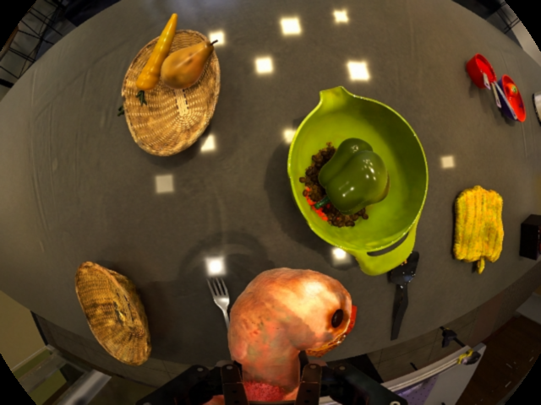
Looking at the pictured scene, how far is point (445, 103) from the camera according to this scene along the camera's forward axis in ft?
1.001

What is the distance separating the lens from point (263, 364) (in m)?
0.112

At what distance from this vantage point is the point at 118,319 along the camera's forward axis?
0.336m

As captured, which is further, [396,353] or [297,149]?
[396,353]

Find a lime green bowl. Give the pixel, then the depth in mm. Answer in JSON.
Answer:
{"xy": [391, 138], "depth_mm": 264}

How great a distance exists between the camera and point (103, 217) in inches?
12.90

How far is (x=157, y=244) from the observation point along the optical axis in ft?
1.072

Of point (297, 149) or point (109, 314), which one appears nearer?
point (297, 149)

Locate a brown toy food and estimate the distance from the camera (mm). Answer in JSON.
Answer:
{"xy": [197, 56], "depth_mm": 240}

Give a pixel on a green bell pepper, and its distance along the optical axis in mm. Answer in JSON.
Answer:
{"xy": [348, 169], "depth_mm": 230}

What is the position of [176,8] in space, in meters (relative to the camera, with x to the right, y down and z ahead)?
(-0.215, -0.445, 0.308)

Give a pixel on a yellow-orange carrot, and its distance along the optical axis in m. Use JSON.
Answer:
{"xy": [147, 81], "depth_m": 0.258}

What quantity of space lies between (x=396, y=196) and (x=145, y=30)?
60.3 centimetres

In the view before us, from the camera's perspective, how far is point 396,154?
10.73 inches

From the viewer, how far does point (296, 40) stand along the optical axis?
30.8 cm

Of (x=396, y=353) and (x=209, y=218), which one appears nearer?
(x=209, y=218)

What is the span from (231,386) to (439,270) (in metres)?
0.431

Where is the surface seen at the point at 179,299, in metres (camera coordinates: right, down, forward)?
(-0.162, 0.174, 0.330)

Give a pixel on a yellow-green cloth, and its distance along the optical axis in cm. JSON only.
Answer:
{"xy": [479, 231], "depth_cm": 28.1}

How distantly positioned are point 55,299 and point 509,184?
1.302 meters

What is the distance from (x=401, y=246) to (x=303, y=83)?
11.33 inches

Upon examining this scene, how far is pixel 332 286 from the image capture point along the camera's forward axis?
0.459 ft

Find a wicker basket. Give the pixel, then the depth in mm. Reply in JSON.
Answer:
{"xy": [96, 290], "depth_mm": 312}
